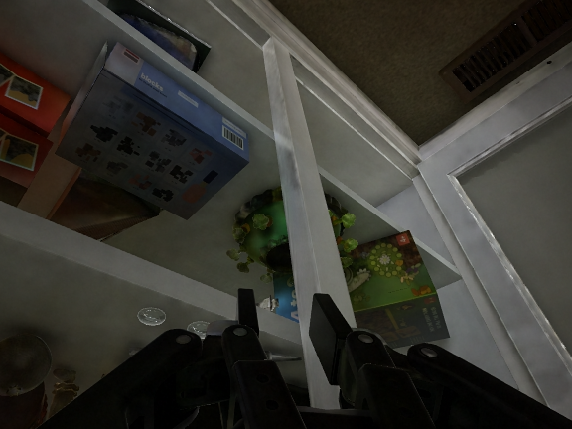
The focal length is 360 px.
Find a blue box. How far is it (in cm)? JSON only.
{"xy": [108, 115], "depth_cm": 38.7}
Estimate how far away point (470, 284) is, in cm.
72.3
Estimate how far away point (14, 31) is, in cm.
38.3
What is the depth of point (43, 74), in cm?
41.9
